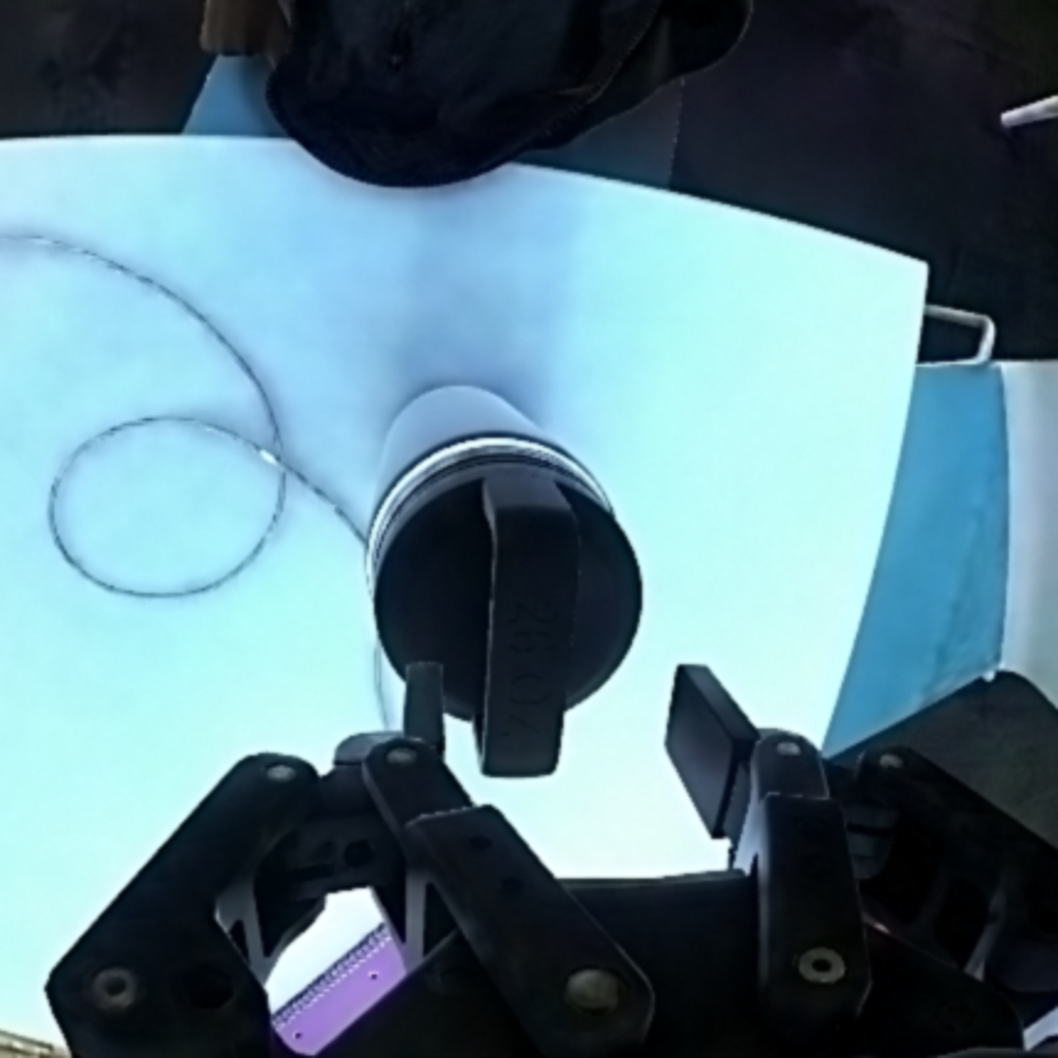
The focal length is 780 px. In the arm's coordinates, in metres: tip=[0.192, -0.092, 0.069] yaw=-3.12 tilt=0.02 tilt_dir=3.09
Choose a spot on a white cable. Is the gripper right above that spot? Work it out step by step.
White cable: pixel (269, 414)
Spot straight below the gripper: (546, 674)
Gap right in the image: about -0.110 m
Gap up in the image: about 0.027 m
Image right, in the arm's axes = (cos(yaw), sin(yaw)) = (cos(-3.12), sin(-3.12)) = (-1.000, -0.022)
Image up, in the arm's axes = (-sin(yaw), cos(yaw)) = (0.022, -1.000)
Move = gap right * image right + gap up * image up = -0.110 * (-1.000, -0.022) + 0.027 * (0.022, -1.000) = (0.111, -0.025) m
Target = tip + move = (0.192, -0.092) + (0.111, -0.025) = (0.303, -0.117) m
Distance to move = sqrt(0.111^2 + (-0.025)^2) = 0.114 m
Lined up (within 0.02 m)? 0.114 >= 0.02, so no
